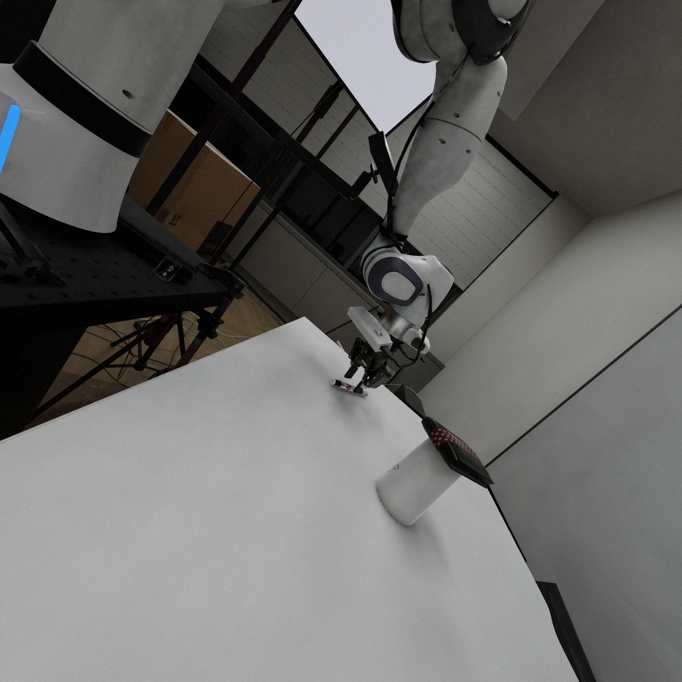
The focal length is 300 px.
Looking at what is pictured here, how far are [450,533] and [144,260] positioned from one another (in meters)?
0.71

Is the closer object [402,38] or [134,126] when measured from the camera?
[134,126]

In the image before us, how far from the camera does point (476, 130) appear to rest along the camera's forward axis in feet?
1.52

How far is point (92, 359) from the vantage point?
1195 mm

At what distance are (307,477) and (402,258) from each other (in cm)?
41.9

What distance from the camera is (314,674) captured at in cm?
23.0

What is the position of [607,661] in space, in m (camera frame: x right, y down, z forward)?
(0.612, 0.737, 0.685)

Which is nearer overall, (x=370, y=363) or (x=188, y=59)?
(x=188, y=59)

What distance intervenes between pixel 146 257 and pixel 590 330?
78.63 inches

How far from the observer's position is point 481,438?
1.67 meters

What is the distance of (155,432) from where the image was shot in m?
0.30

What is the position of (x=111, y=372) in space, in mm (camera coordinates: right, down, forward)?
(-938, 127, 1217)

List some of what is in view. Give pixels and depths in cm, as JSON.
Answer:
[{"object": "dark wallet", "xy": [472, 471], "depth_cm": 42.4}, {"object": "white cup", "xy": [403, 500], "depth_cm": 45.7}]

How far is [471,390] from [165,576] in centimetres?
226.1

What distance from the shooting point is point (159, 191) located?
154.6cm

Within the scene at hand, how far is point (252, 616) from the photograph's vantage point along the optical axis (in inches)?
9.14

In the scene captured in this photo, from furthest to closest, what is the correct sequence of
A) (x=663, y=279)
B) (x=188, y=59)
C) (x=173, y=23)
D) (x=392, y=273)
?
(x=663, y=279)
(x=392, y=273)
(x=188, y=59)
(x=173, y=23)

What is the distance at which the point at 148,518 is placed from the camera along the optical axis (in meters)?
0.24
